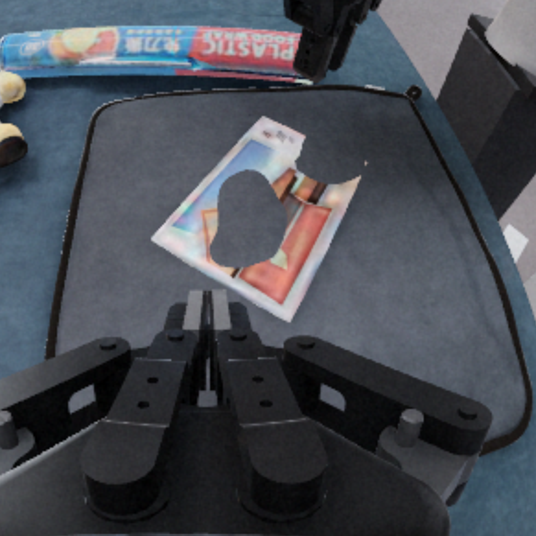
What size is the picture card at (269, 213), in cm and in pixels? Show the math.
Actual size ≈ 9.3 cm
Edges: (207, 176), (327, 248)
Apparent size = √((327 - 207)² + (248 - 176)²) = 140 px
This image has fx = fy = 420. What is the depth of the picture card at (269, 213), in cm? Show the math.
Distance = focal length × actual size / apparent size = 420 × 9.3 / 140 = 27.9 cm
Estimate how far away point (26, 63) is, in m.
0.338
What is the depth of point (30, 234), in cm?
26.5
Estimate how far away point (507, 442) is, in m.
0.178
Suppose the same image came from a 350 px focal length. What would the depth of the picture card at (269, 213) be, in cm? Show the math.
Distance = focal length × actual size / apparent size = 350 × 9.3 / 140 = 23.3 cm
